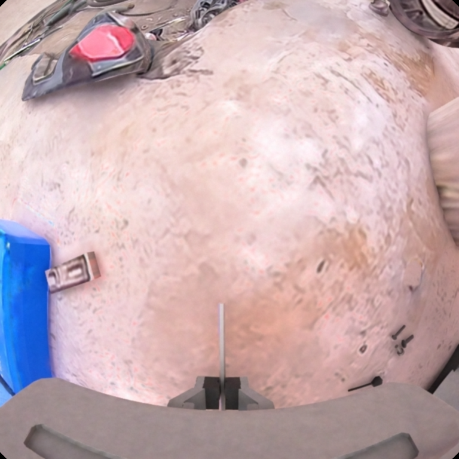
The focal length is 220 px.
Question: Forward distance along the approach axis, fingertips to the black tail light fairing at (120,50), in cm? Number only.
Answer: 3

Question: In the tool frame, what's the up/down move from the current aim to the black tail light fairing at (120,50), in cm?
Answer: 34 up

Question: How far in the gripper's pointing direction does the small brown rectangular block at (66,270) lie beyond the fingertips, in cm? Number only.
Answer: 4

